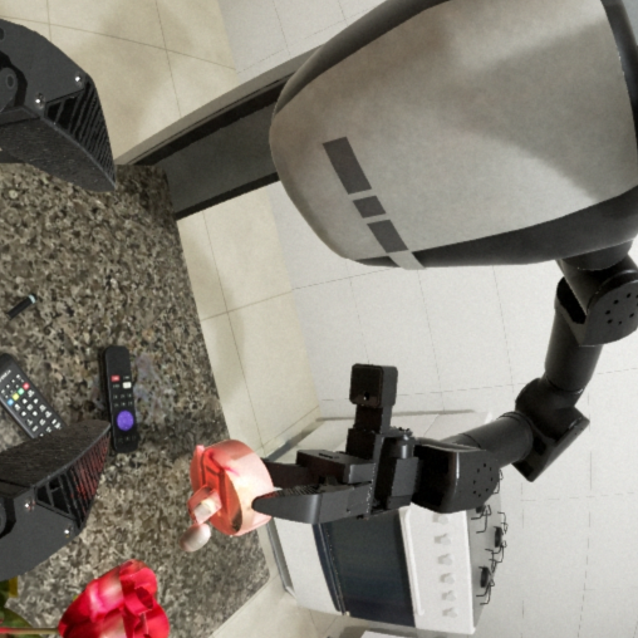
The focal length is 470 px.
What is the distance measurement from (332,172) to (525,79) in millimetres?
180

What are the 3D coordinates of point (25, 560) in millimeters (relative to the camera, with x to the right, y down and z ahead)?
(-76, 66, 97)

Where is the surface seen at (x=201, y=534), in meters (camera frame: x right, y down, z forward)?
(-0.092, 0.176, 0.346)

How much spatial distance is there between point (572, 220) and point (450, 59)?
17.3 centimetres

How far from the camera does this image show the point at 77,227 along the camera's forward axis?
20.92 inches

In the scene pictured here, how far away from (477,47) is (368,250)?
0.751 feet

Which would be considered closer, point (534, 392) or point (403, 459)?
point (403, 459)

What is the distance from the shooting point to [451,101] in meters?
0.30

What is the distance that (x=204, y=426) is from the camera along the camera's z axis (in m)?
0.68

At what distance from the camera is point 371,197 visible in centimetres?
39.6

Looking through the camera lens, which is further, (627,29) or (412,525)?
(412,525)

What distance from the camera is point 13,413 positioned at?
41.0 centimetres

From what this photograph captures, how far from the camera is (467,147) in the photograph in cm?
32.6

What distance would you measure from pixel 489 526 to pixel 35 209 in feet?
5.89

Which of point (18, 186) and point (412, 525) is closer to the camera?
point (18, 186)

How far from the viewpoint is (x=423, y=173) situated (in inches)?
14.13

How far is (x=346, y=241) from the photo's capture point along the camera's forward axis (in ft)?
1.50
